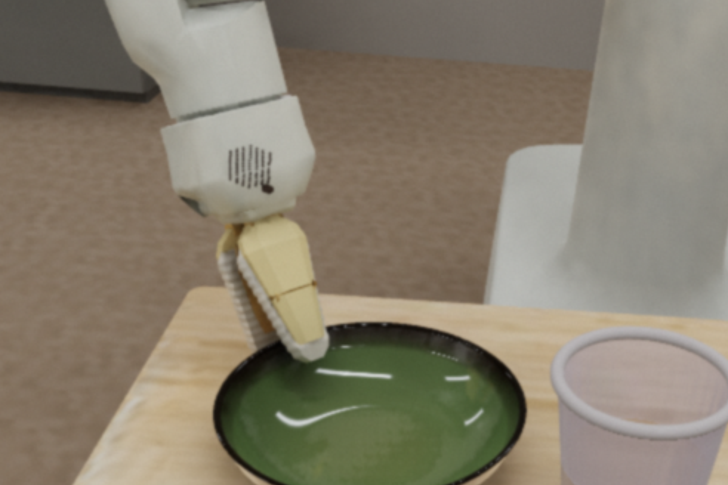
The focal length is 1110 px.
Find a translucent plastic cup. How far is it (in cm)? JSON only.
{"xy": [662, 414], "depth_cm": 67.5}
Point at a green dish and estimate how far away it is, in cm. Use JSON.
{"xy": [413, 413], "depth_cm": 76.6}
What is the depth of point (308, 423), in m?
0.750
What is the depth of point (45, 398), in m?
1.515
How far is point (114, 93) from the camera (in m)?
2.530
